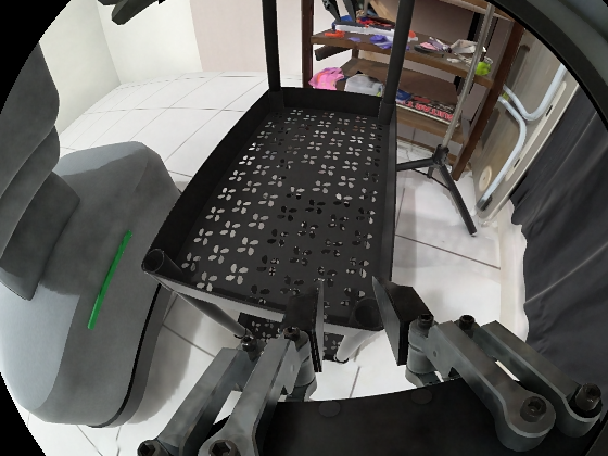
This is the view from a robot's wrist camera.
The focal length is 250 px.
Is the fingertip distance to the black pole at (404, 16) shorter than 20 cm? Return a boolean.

False

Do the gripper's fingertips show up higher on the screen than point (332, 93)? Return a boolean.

False.

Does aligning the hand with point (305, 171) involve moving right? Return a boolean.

False

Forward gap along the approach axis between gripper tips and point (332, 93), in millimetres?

241 mm.

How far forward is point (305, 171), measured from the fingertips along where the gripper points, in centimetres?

15.3 cm.

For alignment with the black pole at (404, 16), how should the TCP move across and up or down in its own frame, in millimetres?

Right by 76 mm, up by 262 mm.

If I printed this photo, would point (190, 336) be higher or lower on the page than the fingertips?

Lower.

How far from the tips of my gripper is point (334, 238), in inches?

3.5 in.

